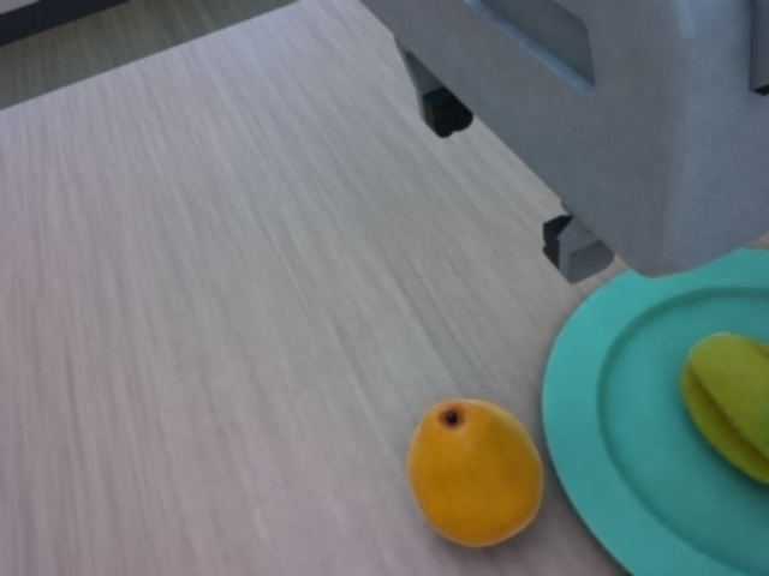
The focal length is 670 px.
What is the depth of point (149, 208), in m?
0.596
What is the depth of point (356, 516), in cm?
38.5
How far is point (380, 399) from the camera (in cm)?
43.2
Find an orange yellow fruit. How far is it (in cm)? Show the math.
Position in the image: (451, 481)
Endpoints: (440, 403), (507, 537)
Span in the image = sqrt((507 - 440)^2 + (537 - 403)^2) = 150 px
Physical span: about 7.5 cm
Depth = focal length * physical span / span in the image = 670 * 7.5 / 150 = 33.5 cm
